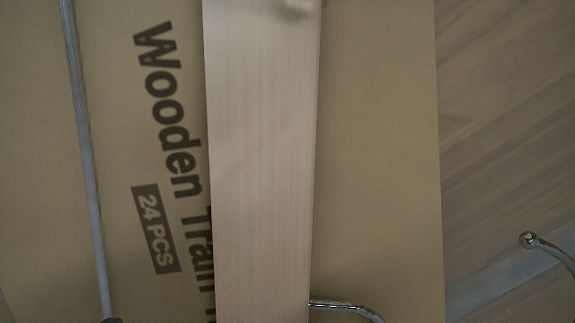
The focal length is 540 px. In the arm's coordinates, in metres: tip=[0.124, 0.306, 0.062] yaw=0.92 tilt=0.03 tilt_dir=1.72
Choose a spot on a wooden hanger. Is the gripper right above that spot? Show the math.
Wooden hanger: pixel (241, 96)
Where the gripper would land: (274, 228)
Offset right in the image: about -0.009 m
Offset up in the image: about 0.038 m
Image right, in the arm's axes = (cos(yaw), sin(yaw)) = (cos(0.92), sin(0.92)) = (0.606, 0.796)
Image up, in the arm's axes = (-sin(yaw), cos(yaw)) = (-0.796, 0.606)
Move = offset right * image right + offset up * image up = -0.009 * (0.606, 0.796) + 0.038 * (-0.796, 0.606) = (-0.036, 0.016) m
New position = tip + move = (0.124, 0.306) + (-0.036, 0.016) = (0.088, 0.322) m
Distance to move = sqrt((-0.036)^2 + 0.016^2) = 0.039 m
Lined up (within 0.02 m)? 0.039 >= 0.02, so no
